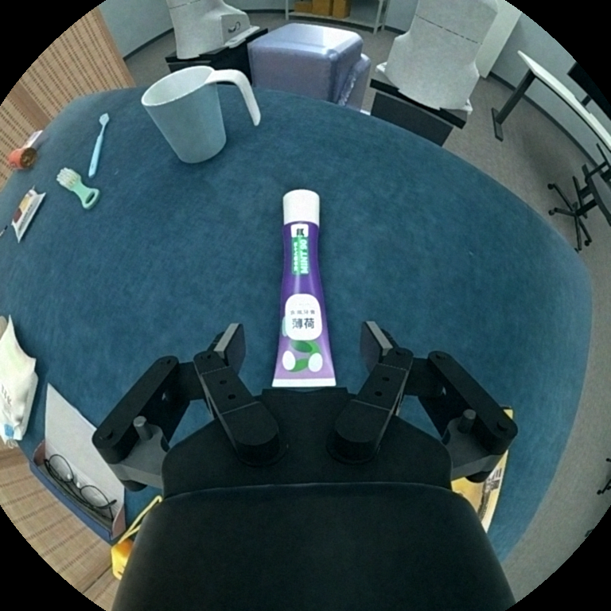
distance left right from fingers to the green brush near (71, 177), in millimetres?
left by 361 millimetres
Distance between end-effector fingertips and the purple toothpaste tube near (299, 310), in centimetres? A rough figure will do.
4 centimetres
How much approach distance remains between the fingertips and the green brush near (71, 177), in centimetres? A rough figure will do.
16 centimetres
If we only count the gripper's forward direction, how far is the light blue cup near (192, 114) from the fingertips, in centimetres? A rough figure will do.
9 centimetres
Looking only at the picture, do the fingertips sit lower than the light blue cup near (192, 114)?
yes
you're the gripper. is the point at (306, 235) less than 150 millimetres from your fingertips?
yes
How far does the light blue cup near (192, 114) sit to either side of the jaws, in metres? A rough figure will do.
left by 0.11 metres
